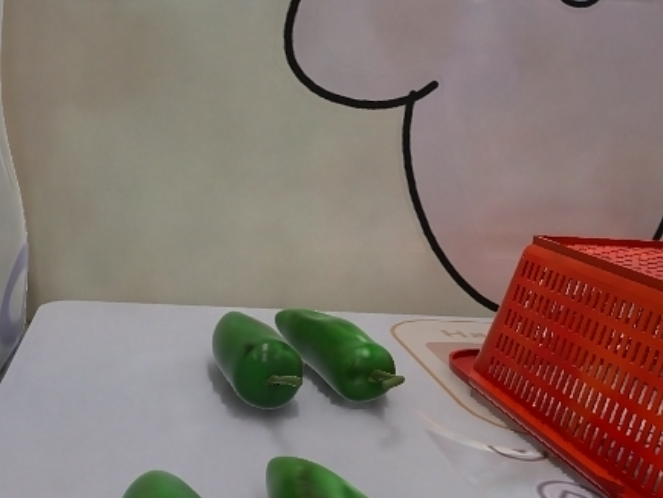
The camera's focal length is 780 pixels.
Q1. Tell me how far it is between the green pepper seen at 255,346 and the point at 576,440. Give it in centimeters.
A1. Around 18.3 centimeters

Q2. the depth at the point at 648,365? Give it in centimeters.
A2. Around 40.6 centimeters

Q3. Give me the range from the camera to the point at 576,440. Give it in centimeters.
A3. Around 44.0 centimeters

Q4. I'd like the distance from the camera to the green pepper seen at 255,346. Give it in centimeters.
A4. Around 43.6 centimeters

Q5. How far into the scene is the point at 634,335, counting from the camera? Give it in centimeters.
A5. Around 42.0 centimeters

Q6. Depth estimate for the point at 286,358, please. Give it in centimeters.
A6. Around 43.8 centimeters

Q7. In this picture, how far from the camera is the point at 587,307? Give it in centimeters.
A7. Around 46.0 centimeters

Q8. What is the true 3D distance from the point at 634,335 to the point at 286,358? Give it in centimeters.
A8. Around 18.5 centimeters

